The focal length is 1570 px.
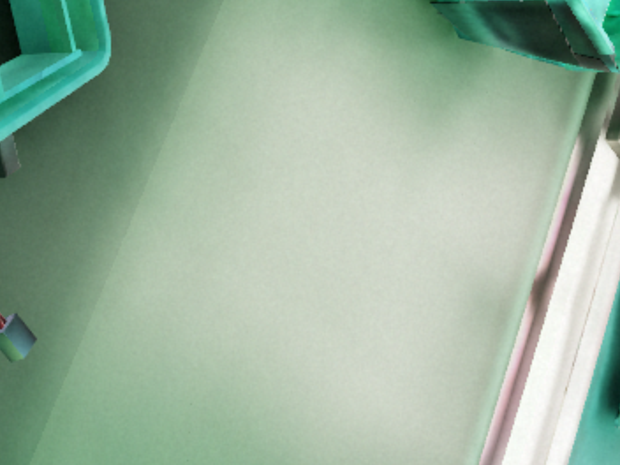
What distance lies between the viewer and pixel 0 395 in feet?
1.004

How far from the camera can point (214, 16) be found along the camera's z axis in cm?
34.8

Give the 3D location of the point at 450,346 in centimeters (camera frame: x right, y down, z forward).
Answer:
(3.9, 3.2, 44.0)

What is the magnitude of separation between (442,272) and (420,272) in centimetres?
1.2

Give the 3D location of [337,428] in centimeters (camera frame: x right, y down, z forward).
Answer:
(0.7, 4.9, 39.8)

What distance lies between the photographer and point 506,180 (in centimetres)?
45.9

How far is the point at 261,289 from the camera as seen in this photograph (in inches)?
14.53

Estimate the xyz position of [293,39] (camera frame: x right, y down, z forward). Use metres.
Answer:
(-0.004, -0.046, 0.372)

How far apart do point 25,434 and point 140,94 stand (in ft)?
0.243

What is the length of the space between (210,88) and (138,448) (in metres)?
0.080

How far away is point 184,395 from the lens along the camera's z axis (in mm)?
350

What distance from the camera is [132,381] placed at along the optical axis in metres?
0.336

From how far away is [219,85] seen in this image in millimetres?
351

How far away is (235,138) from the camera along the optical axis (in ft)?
1.172

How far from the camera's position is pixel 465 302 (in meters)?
0.445
